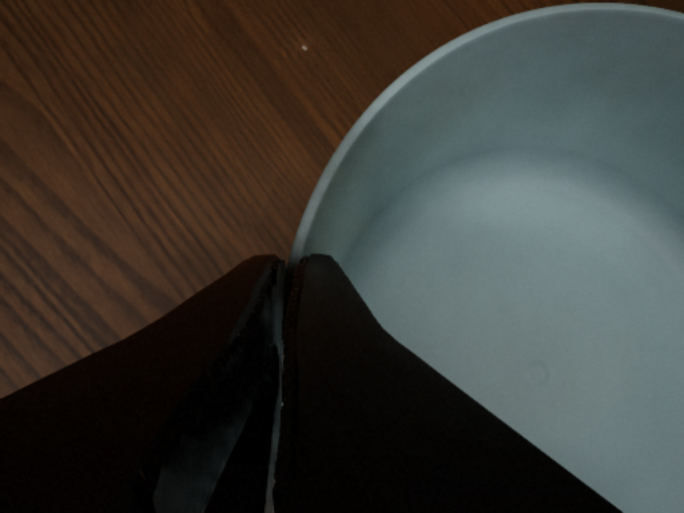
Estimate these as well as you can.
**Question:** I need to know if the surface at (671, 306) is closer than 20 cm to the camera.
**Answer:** yes

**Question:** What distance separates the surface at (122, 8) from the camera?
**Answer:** 28.5 cm

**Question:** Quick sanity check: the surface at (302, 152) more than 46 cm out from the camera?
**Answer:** no

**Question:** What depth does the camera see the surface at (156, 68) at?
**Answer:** 28.3 cm

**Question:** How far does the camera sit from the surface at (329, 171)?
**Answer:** 9.4 cm

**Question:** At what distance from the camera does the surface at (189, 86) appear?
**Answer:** 28.4 cm

